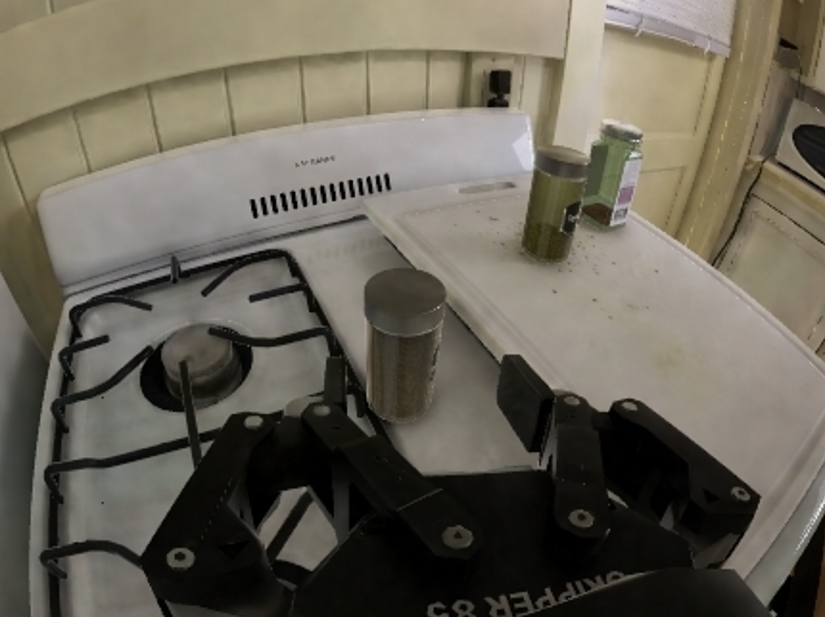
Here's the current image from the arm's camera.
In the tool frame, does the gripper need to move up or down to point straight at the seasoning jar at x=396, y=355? down
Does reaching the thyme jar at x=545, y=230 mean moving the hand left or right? right
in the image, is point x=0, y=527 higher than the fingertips Nope
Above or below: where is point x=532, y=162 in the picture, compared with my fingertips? Above
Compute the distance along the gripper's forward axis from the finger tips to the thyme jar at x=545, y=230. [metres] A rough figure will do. 0.17
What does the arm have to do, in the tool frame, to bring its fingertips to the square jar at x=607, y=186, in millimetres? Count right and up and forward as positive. (221, 74, 218)
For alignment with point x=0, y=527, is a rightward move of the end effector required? Nope
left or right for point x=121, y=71 left
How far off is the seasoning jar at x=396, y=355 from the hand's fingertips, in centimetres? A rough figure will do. 7
